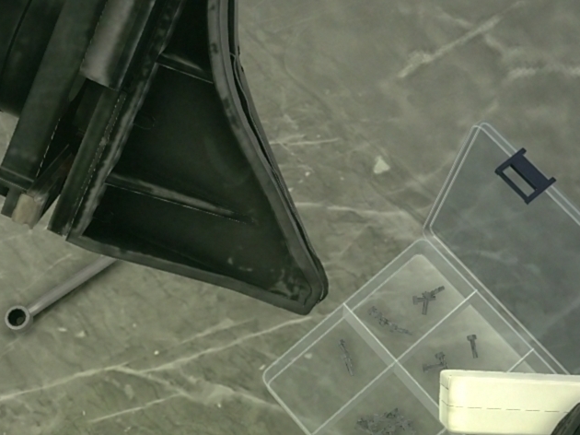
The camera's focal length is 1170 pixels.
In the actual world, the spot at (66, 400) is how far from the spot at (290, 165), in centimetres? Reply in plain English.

Measured in 3D, the distance from the spot at (66, 400) to the spot at (290, 165) is 20.9 cm.

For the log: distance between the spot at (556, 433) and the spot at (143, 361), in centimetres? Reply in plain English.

The spot at (556, 433) and the spot at (143, 361) sit about 39.0 cm from each other.

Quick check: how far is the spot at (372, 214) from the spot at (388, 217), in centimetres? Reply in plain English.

The distance separating the spot at (372, 214) and the spot at (388, 217) is roughly 1.0 cm.

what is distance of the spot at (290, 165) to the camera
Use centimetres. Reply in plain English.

The depth of the spot at (290, 165) is 77.5 cm.

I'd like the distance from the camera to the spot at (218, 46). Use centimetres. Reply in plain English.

Along the camera's viewing axis, the spot at (218, 46) is 32.9 cm out.

